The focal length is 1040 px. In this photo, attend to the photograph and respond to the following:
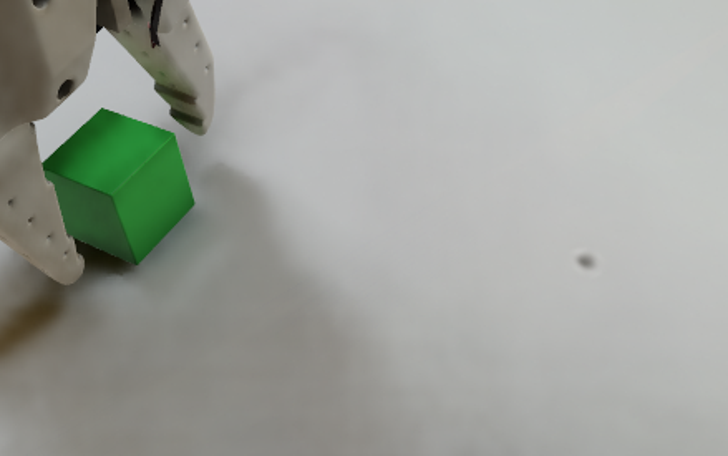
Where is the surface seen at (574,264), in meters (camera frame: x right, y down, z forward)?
(0.048, 0.009, 0.246)

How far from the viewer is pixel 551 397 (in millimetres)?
221

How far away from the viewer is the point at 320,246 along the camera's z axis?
258 millimetres

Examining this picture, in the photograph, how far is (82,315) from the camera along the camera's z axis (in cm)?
24.8

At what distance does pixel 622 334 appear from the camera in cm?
23.1

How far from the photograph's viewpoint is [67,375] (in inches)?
9.28

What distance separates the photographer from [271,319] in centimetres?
24.2

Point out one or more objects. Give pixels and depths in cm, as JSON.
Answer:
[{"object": "green cube", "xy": [123, 201], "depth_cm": 24.5}]

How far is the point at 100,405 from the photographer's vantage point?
229 millimetres

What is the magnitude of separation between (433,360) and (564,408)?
30 mm

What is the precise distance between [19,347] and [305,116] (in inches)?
4.06

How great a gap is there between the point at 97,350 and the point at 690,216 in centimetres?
14.3

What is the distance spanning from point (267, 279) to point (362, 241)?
0.083ft

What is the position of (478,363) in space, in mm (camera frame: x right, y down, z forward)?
(24, 30, 228)

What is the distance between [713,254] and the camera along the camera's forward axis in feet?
0.802
